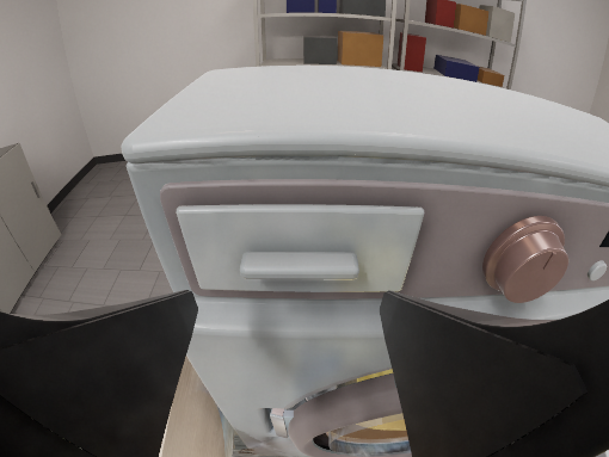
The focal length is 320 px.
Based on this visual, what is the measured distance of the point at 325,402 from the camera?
0.21 metres

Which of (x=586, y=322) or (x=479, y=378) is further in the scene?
(x=479, y=378)

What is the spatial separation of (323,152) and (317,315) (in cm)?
8.9

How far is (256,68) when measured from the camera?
21.0 cm

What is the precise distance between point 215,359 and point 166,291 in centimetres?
177.7

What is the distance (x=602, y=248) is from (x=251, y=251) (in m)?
0.21

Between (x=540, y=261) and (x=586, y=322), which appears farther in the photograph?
(x=540, y=261)

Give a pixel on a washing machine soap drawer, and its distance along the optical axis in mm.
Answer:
(343,252), 135 mm

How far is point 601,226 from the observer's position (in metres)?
0.13

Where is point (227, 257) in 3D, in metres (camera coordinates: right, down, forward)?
(-0.034, 0.012, 0.138)

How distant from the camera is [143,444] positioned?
0.07 meters

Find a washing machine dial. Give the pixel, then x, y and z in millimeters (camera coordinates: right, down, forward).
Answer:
(526,253), at (99, 10, 120)

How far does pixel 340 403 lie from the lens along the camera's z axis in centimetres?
19.6

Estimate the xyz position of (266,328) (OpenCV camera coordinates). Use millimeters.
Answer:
(-20, 52, 160)

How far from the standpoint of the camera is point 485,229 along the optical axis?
5.19 inches

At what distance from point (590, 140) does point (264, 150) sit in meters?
0.20

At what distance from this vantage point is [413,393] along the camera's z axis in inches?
3.18

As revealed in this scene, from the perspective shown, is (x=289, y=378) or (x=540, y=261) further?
(x=289, y=378)

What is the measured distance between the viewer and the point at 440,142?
0.11 metres
